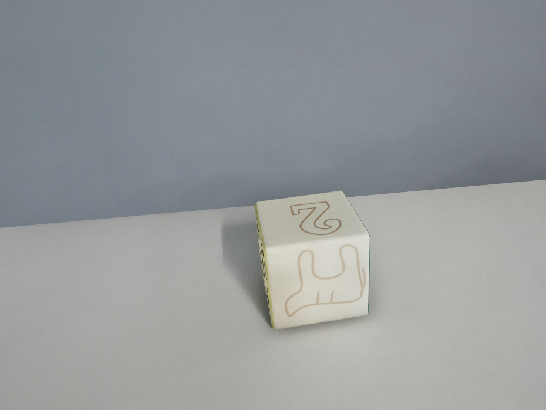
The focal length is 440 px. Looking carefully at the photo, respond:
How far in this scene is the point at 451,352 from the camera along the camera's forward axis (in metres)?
0.123

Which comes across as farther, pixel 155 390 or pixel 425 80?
pixel 425 80

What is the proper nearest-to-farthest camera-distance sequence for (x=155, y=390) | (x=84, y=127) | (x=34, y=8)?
(x=155, y=390), (x=34, y=8), (x=84, y=127)

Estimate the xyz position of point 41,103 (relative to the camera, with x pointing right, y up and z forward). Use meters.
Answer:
(-0.096, 0.042, 0.186)

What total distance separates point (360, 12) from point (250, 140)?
69 millimetres

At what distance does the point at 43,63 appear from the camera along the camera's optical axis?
17.8cm

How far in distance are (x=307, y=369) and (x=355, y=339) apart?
0.059ft

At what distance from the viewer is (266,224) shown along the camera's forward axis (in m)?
0.134

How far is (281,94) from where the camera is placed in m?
0.187

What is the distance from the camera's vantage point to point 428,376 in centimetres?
11.7

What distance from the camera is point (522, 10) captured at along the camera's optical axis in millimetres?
175

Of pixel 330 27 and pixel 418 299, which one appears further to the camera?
pixel 330 27

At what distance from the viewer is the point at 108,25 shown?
0.173 meters

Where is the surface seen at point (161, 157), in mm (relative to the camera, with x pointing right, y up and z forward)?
(-50, 21, 199)

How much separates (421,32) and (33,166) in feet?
0.577

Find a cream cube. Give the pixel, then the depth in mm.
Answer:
[319,231], 128 mm

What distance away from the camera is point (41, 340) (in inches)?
5.58

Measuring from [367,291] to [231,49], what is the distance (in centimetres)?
10.9
